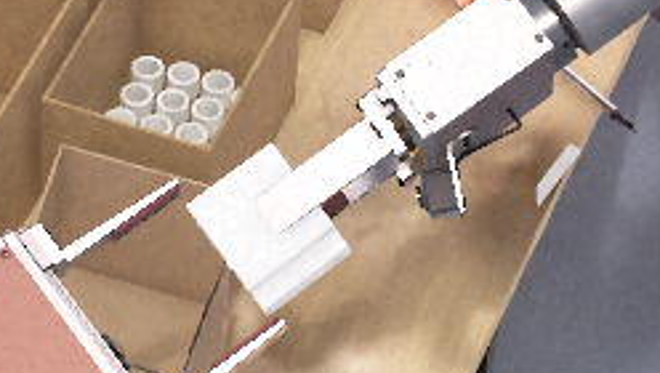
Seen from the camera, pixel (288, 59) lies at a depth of 2.49 m.
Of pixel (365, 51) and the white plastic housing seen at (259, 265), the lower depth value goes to the white plastic housing seen at (259, 265).
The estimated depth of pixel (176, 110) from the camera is 2.50 m.
